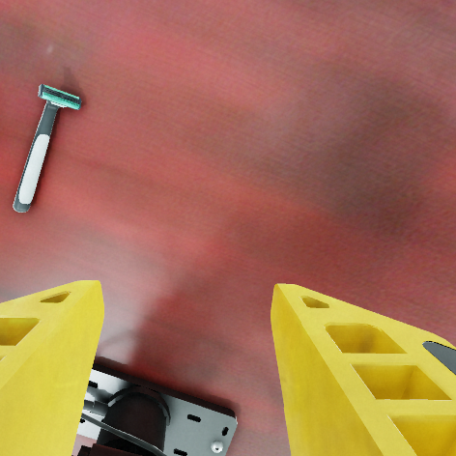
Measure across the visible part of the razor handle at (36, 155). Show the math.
Physical size ~ 10.6 cm
Edge pixels: (19, 212), (52, 104)
Size in the image = sqrt((52 - 19)**2 + (212 - 104)**2) = 113 px
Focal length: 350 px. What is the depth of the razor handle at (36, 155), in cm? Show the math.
Depth = focal length * physical size / size in the image = 350 * 10.6 / 113 = 32.8 cm
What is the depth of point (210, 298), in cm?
35.4
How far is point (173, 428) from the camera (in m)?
0.353
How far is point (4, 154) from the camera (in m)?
0.336
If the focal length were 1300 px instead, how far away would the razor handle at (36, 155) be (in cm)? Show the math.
Depth = focal length * physical size / size in the image = 1300 * 10.6 / 113 = 121.9 cm
